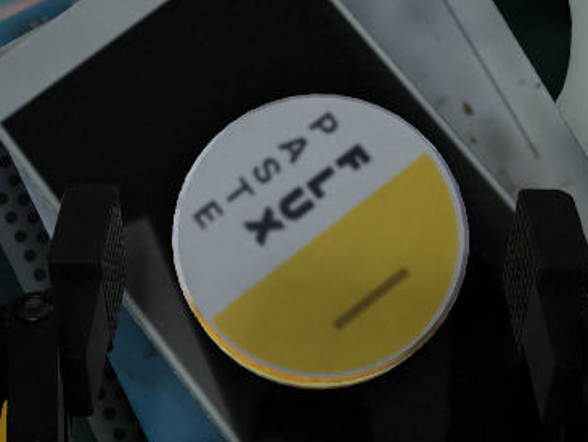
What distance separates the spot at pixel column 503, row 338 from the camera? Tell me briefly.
7.3 inches or so.
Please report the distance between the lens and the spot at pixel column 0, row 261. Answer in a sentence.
It's 9.5 inches away.
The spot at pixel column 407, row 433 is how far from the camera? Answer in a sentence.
The spot at pixel column 407, row 433 sits about 7.2 inches away.
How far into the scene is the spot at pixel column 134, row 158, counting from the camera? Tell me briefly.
7.6 inches or so.
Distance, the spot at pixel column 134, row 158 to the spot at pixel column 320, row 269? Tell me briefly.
Best guess: 1.7 inches.
